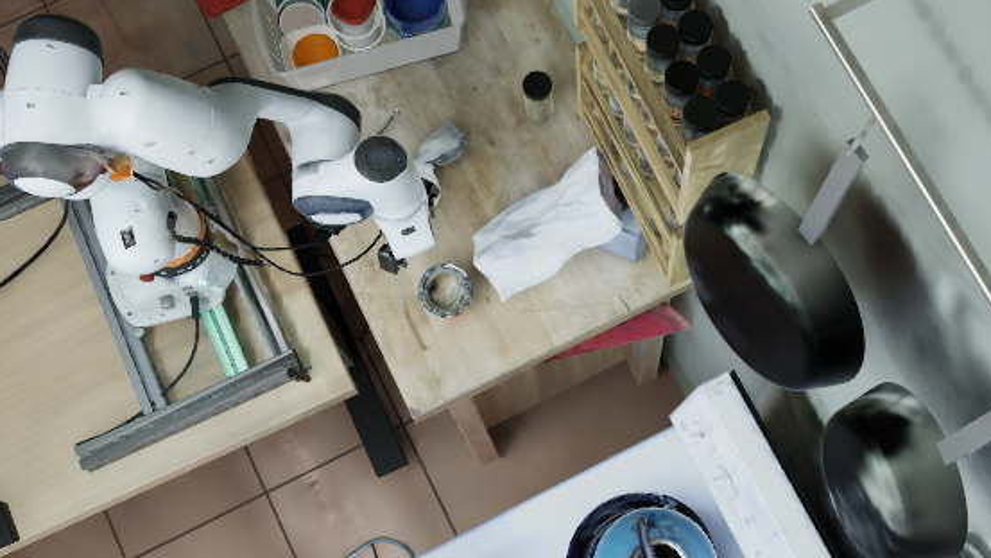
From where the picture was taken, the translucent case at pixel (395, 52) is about 222 centimetres away.
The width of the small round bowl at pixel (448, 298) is 9 centimetres.
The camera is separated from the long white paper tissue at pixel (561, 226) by 207 centimetres.
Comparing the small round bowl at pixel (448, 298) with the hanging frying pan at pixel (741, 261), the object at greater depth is the small round bowl.
